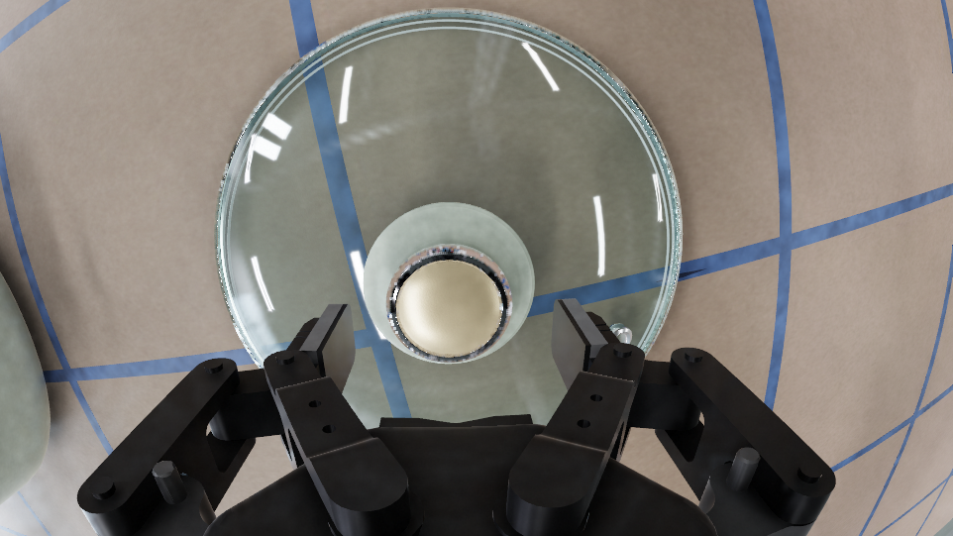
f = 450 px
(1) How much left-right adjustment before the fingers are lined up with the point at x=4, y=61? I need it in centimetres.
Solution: left: 30
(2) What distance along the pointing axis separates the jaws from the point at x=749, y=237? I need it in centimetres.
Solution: 7
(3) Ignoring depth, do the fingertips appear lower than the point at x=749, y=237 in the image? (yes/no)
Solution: Yes
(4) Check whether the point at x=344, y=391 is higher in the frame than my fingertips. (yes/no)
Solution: No
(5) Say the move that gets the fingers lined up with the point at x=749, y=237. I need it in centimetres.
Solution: right: 17, up: 2
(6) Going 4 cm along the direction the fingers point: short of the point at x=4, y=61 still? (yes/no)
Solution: Yes
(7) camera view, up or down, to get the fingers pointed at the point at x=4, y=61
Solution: up
